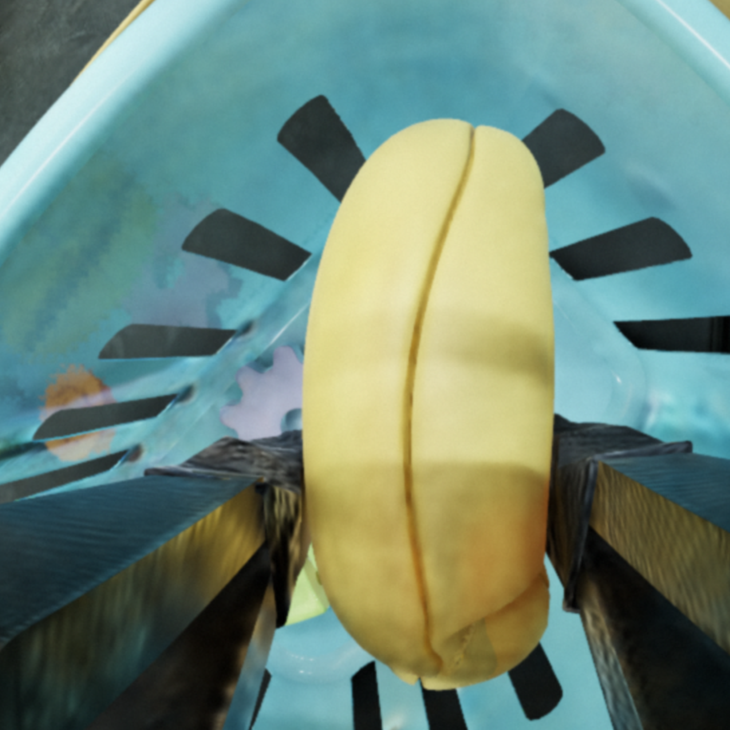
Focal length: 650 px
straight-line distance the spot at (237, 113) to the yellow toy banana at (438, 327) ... 0.062m
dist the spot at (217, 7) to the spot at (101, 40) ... 0.161m
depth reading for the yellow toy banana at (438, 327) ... 0.071m
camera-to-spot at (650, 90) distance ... 0.092m
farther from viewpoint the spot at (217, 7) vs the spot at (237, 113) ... The spot at (237, 113)
